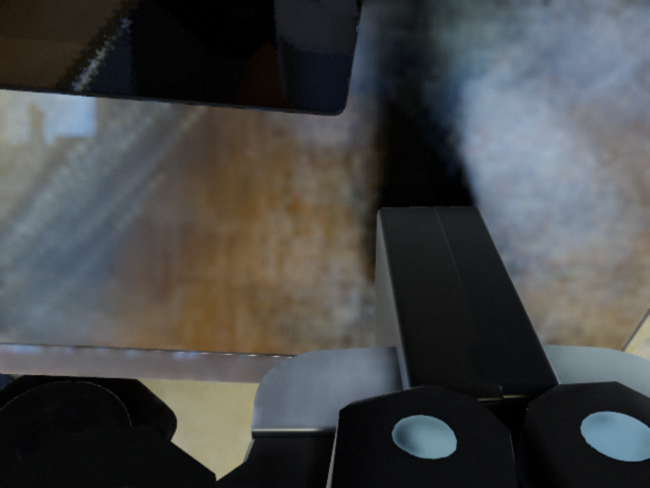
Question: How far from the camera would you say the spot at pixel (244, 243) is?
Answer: 9.0 cm

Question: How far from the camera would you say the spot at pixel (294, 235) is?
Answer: 8.9 cm

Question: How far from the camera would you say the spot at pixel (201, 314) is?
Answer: 9.9 cm

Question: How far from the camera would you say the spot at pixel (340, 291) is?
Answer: 9.7 cm

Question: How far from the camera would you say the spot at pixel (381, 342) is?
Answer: 8.1 cm

